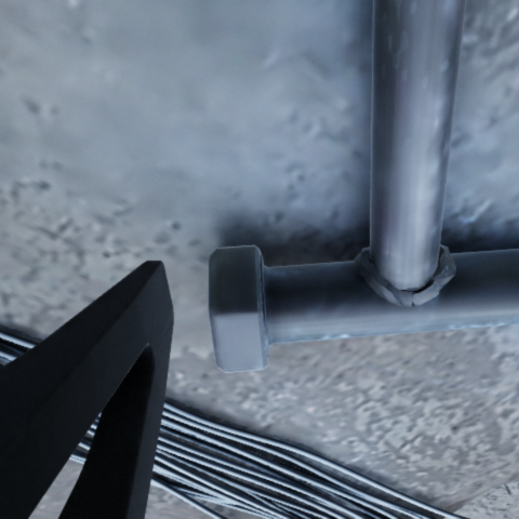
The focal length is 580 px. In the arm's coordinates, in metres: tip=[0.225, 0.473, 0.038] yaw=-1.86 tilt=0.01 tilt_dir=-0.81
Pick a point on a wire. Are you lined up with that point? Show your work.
Wire: pixel (281, 475)
Spot straight below the gripper: (330, 59)
Offset right in the picture ≈ -0.022 m
Offset up in the picture ≈ -0.242 m
Picture right, in the arm's axes = (cos(yaw), sin(yaw)) = (cos(-1.86), sin(-1.86)) = (-0.285, -0.958)
Picture up, in the arm's axes = (-sin(yaw), cos(yaw)) = (0.958, -0.285)
Move = offset right * picture right + offset up * picture up = -0.022 * (-0.285, -0.958) + (-0.242) * (0.958, -0.285) = (-0.226, 0.090) m
New position = tip + move = (0.225, 0.473) + (-0.226, 0.090) = (-0.001, 0.563) m
Length of the move = sqrt((-0.226)^2 + 0.090^2) = 0.243 m
Lined up (within 0.02 m)? 0.243 >= 0.02, so no
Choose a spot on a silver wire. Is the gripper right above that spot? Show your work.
Silver wire: pixel (298, 497)
Spot straight below the gripper: (330, 59)
Offset right in the picture ≈ -0.012 m
Offset up in the picture ≈ -0.253 m
Picture right, in the arm's axes = (cos(yaw), sin(yaw)) = (cos(-1.86), sin(-1.86)) = (-0.285, -0.958)
Picture up, in the arm's axes = (-sin(yaw), cos(yaw)) = (0.958, -0.285)
Move = offset right * picture right + offset up * picture up = -0.012 * (-0.285, -0.958) + (-0.253) * (0.958, -0.285) = (-0.239, 0.084) m
New position = tip + move = (0.225, 0.473) + (-0.239, 0.084) = (-0.014, 0.557) m
Length of the move = sqrt((-0.239)^2 + 0.084^2) = 0.253 m
Lined up (within 0.02 m)? 0.253 >= 0.02, so no
